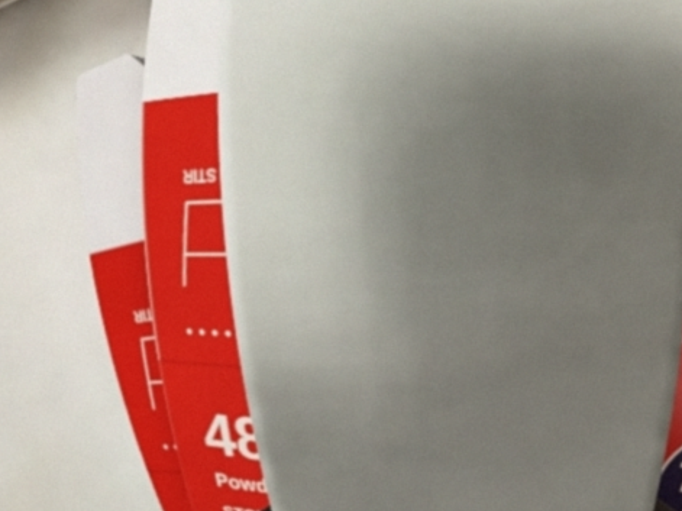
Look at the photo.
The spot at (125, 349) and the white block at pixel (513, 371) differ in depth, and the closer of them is the white block at pixel (513, 371).
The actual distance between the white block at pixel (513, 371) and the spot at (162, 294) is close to 0.158 m.
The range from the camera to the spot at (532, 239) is 0.028 m.
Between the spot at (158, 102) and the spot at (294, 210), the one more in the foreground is the spot at (294, 210).
